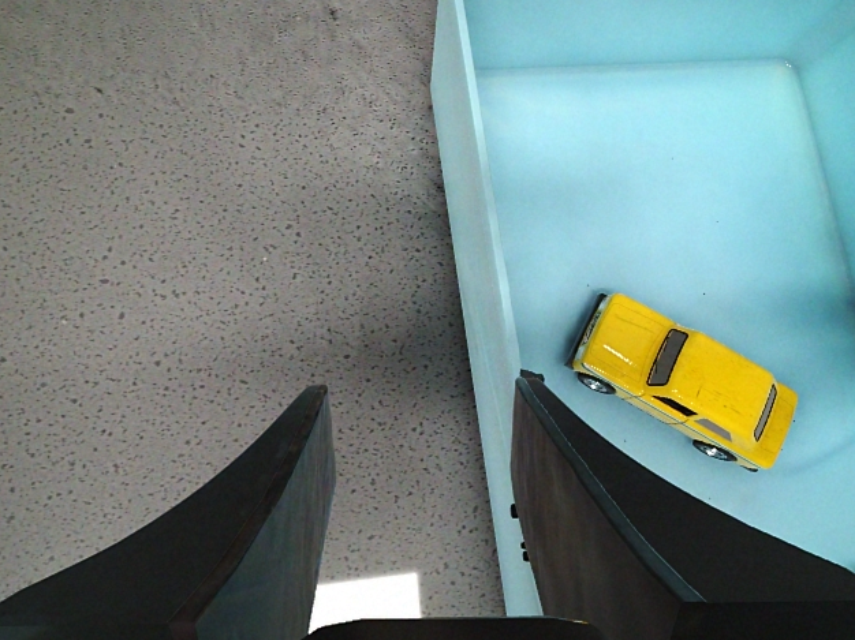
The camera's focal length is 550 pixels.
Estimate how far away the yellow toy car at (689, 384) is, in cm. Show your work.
Actual span ≈ 10.4 cm
Edges: (583, 324), (785, 439)
Span in the image = √((785 − 583)² + (439 − 324)²) = 232 px
Depth = focal length × actual span ÷ span in the image = 550 × 10.4 ÷ 232 = 24.7 cm
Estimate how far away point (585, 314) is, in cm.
27.8
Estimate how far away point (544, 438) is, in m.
0.090
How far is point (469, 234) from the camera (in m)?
0.225
